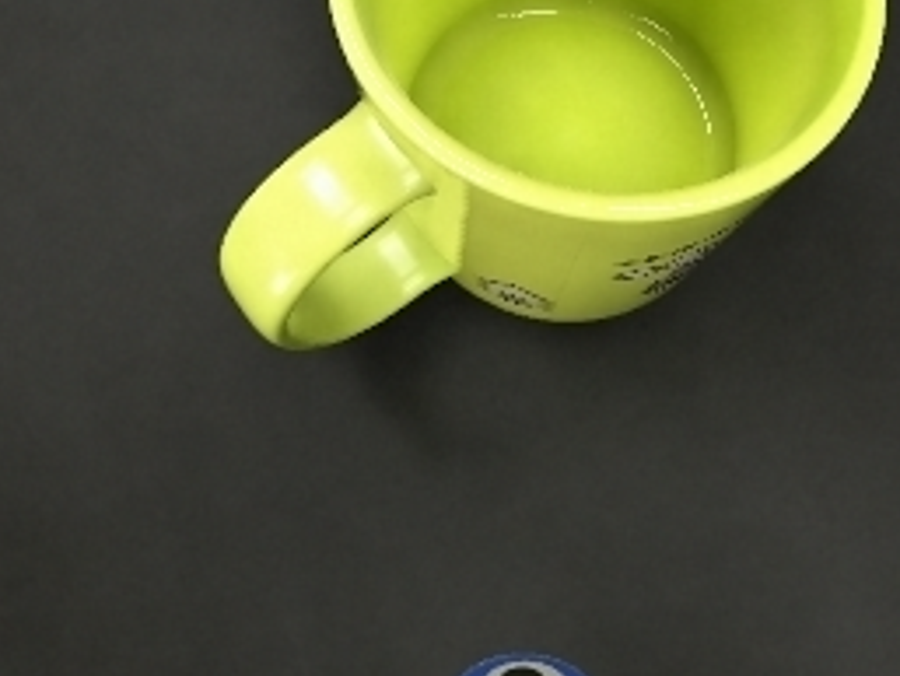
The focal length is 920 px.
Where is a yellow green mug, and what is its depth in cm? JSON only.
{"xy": [548, 92], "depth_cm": 21.6}
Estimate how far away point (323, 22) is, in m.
0.231
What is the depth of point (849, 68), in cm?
12.7
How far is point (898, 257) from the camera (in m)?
0.220
